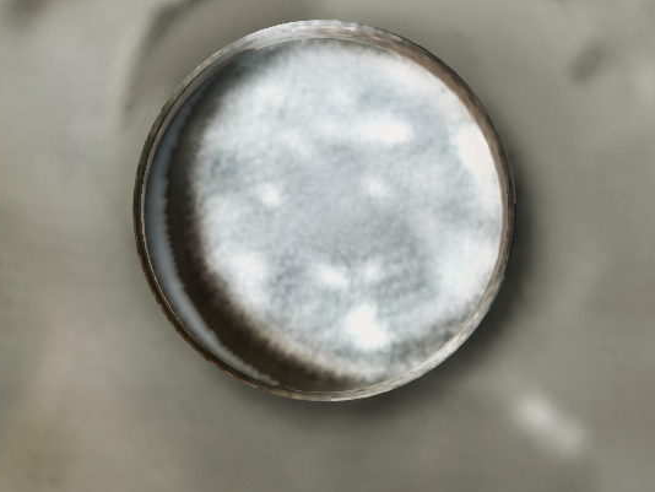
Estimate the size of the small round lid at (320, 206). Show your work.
Real size ≈ 9.5 cm
Opposite edges: (189, 75), (459, 345)
Size in pixels = √((459 − 189)² + (345 − 75)²) = 382 px
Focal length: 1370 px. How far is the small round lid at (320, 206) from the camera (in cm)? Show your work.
Distance = focal length × real size ÷ size in pixels = 1370 × 9.5 ÷ 382 = 34.1 cm
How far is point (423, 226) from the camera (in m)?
0.341
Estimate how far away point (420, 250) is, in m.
0.341
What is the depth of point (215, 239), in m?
0.340
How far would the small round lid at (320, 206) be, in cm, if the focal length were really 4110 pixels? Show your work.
Distance = focal length × real size ÷ size in pixels = 4110 × 9.5 ÷ 382 = 102.2 cm
